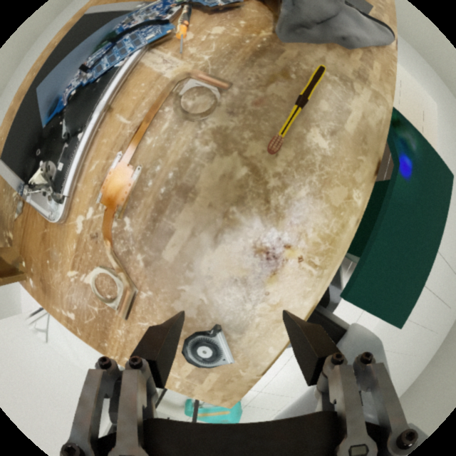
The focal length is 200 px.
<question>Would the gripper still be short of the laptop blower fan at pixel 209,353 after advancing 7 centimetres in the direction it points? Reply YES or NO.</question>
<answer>NO</answer>
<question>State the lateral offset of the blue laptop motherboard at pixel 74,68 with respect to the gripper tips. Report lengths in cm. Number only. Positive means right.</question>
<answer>-20.6</answer>
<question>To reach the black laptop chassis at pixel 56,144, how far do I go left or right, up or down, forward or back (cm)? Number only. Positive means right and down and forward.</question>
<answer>-20.6, -15.4, +4.6</answer>
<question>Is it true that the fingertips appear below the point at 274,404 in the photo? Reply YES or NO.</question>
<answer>NO</answer>
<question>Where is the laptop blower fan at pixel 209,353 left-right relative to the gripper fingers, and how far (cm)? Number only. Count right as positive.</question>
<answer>-2.4</answer>
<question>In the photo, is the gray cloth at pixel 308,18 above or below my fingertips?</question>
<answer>above</answer>
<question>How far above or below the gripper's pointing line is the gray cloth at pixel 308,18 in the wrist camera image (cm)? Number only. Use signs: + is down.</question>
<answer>-30.8</answer>
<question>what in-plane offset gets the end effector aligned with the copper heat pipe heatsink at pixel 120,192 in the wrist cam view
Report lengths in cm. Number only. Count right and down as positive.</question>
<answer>-10.9, -8.8</answer>
